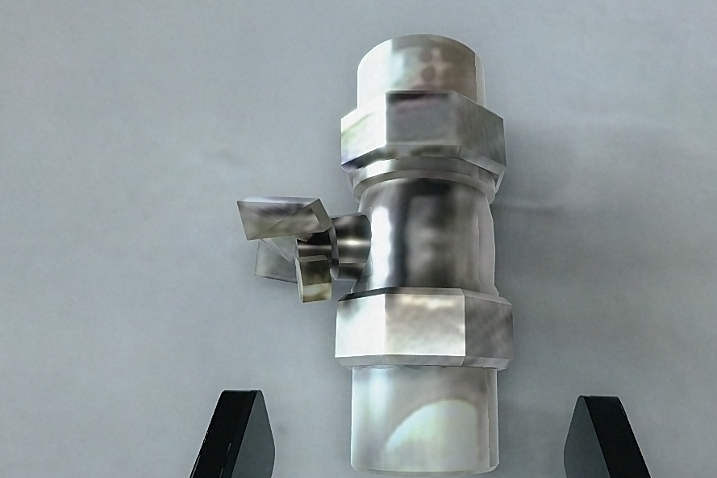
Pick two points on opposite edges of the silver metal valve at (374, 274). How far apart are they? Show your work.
True size ≈ 9.6 cm
Edge pixels: (366, 54), (383, 474)
Size in the image = √((383 − 366)² + (474 − 54)²) = 420 px
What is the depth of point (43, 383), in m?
0.147
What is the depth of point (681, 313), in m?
0.149
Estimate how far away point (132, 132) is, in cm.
16.3
